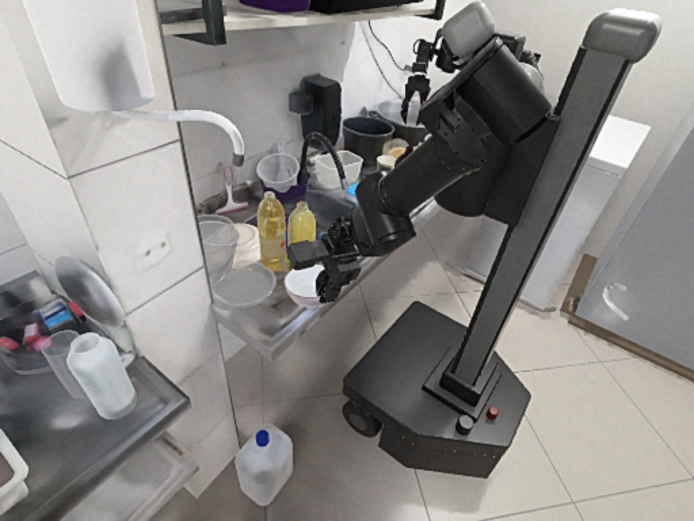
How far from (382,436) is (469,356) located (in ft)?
1.559

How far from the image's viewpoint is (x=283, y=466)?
1358mm

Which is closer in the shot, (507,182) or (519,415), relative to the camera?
(507,182)

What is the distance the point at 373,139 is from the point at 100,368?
1.278 metres

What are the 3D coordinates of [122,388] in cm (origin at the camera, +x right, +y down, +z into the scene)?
(-42.6, 24.3, 75.5)

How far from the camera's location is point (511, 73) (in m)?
0.491

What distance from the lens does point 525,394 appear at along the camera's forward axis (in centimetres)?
150.6

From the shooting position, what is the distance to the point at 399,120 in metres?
2.026

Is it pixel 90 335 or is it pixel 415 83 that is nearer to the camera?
pixel 90 335

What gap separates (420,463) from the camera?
1476 mm

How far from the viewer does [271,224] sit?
1.041m

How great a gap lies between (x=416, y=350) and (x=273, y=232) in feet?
2.854

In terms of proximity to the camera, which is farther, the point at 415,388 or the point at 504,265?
the point at 415,388

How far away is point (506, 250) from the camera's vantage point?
1.060m

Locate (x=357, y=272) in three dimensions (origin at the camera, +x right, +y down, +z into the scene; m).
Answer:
(0.021, 0.024, 0.835)

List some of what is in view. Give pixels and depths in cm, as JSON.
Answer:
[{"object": "blue packet", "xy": [65, 319], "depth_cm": 87.3}, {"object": "white canister", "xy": [259, 478], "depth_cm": 125.7}, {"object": "yellow oil bottle", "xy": [274, 221], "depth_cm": 103.9}, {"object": "clear lid", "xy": [239, 292], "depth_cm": 108.1}]

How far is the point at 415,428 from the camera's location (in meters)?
1.368

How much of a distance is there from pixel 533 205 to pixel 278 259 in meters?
0.677
